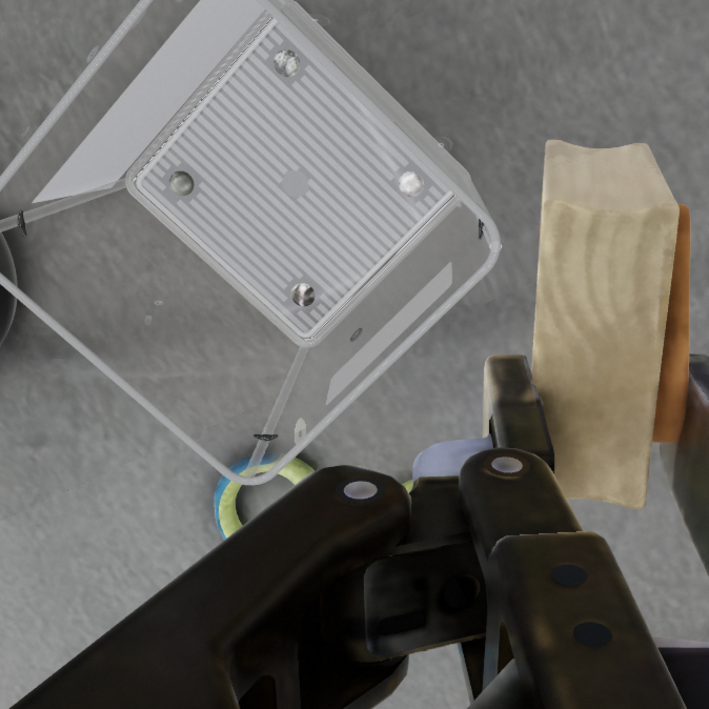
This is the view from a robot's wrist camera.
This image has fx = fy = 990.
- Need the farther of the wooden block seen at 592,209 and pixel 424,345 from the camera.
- Pixel 424,345 is farther.
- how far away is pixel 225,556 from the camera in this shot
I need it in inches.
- Pixel 225,556 sits about 4.2 in away.
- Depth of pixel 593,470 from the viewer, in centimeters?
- The camera is 15.6 cm from pixel 593,470.
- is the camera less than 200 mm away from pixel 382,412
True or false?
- false
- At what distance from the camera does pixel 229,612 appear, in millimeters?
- Pixel 229,612 sits about 98 mm away.
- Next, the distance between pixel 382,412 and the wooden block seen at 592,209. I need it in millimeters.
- Roughly 205 mm in a straight line.
